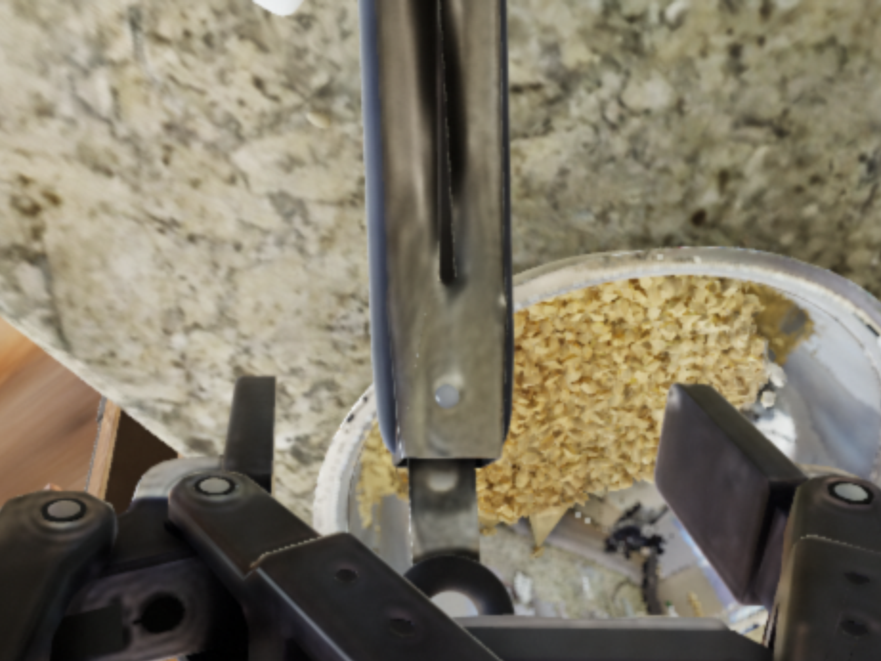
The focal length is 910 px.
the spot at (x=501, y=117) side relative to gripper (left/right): Right
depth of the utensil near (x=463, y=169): 18.0 cm
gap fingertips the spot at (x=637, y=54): 20.8 cm
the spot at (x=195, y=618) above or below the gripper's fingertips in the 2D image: Below
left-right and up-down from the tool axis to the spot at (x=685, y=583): Right by 15.2 cm / down by 19.4 cm
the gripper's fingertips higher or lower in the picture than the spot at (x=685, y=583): Higher
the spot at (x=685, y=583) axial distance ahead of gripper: 20.3 cm
